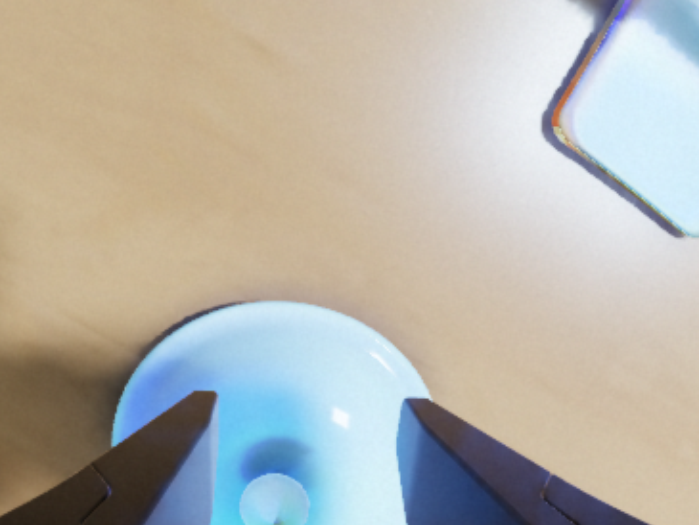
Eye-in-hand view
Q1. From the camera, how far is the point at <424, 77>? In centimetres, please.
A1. 18.4 cm

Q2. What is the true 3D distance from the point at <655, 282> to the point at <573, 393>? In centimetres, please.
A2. 4.6 cm

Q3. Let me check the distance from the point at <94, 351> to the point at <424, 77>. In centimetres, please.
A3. 12.8 cm

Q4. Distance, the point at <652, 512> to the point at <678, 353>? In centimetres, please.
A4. 6.3 cm

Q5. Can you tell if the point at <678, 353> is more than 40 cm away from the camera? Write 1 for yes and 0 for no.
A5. 0

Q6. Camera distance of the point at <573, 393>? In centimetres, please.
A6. 20.4 cm

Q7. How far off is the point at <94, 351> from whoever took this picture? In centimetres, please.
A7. 18.6 cm

